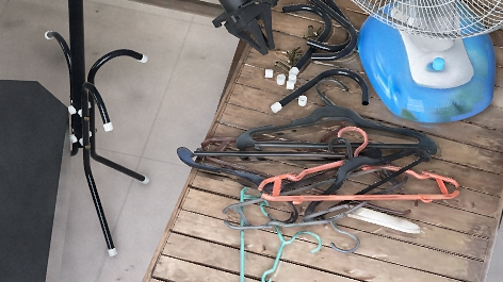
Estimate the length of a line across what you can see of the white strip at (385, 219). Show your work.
Real span ≈ 11.5 cm
Edge pixels: (354, 211), (420, 229)
Apparent span = √((420 − 354)² + (229 − 211)²) = 68 px
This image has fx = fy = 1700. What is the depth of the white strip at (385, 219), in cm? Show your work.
Distance = focal length × real span / apparent span = 1700 × 11.5 / 68 = 287.5 cm
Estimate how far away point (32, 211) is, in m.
2.856
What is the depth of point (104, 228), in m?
3.100
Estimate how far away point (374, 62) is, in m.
3.027
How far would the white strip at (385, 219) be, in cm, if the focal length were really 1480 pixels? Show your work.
Distance = focal length × real span / apparent span = 1480 × 11.5 / 68 = 250.3 cm
